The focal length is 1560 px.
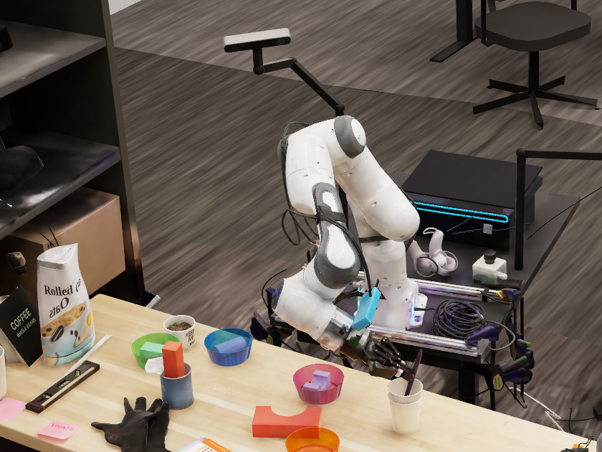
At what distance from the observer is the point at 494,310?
13.531ft

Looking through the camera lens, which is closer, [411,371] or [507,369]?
[411,371]

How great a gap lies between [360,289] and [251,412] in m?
0.690

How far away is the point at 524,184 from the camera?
418.6 centimetres

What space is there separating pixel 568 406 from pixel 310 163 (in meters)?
2.058

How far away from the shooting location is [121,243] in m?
4.667

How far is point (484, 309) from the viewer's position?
4131 mm

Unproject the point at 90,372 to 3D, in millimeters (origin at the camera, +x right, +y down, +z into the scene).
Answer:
(-508, 354, 3768)

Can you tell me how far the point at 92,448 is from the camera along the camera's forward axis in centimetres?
350.3

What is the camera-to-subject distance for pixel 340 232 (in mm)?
3420

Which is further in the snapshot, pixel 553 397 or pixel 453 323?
pixel 553 397

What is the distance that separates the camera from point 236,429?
3541mm

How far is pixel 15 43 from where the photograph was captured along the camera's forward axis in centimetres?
439.5

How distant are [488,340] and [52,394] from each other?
1.114 metres

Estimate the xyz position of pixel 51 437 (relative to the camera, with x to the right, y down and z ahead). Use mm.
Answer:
(-567, 480, 3549)

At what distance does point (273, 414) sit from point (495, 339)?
27.91 inches

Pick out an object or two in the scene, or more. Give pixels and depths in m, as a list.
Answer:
- red arch block (261, 425): 3.492 m
- black glove (130, 435): 3.493 m
- pink paper (6, 405): 3.675 m

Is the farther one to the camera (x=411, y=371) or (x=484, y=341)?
(x=484, y=341)
